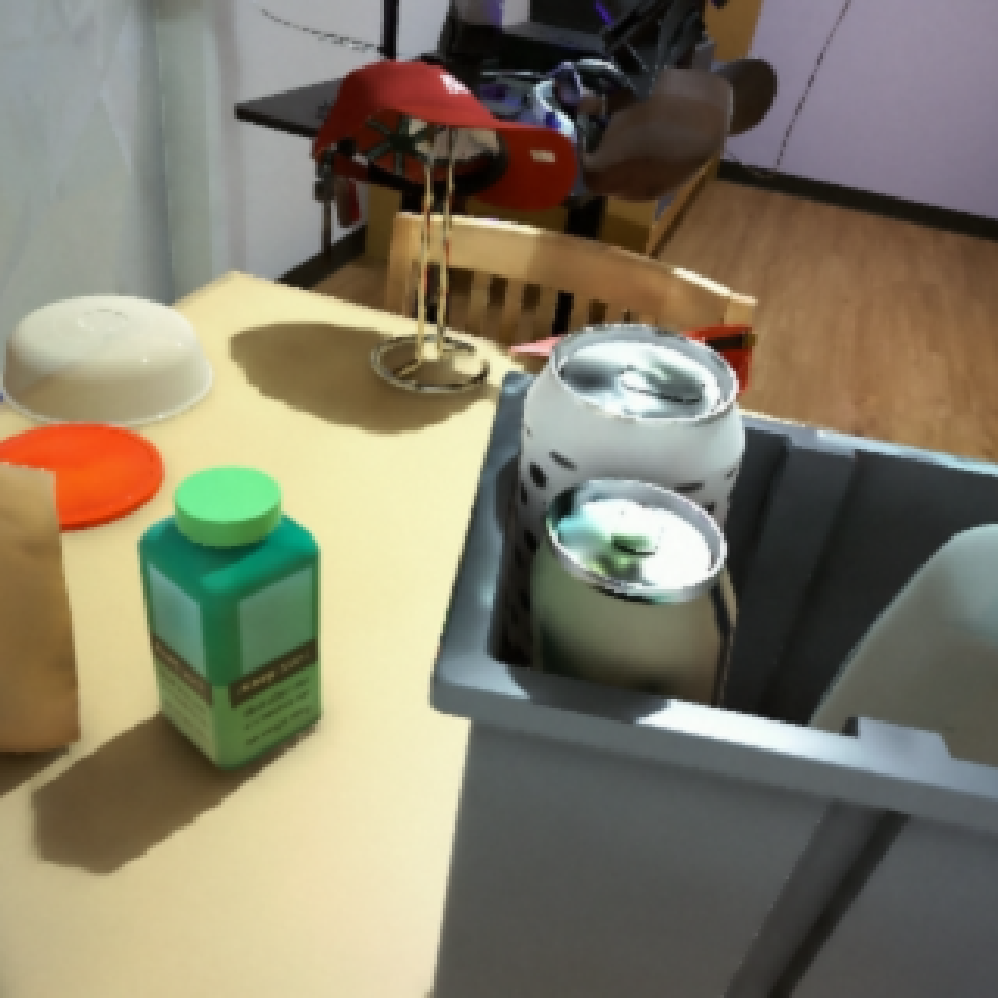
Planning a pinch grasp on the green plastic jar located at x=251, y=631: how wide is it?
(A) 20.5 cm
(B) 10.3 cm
B
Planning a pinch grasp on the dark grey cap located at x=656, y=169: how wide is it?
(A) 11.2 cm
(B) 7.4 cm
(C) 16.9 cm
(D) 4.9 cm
A
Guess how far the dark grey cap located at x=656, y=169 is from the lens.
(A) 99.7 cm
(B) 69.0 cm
A
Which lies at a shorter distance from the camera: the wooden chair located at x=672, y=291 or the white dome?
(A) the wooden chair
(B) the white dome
B
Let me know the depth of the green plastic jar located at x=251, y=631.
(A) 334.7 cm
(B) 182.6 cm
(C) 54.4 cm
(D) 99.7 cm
C
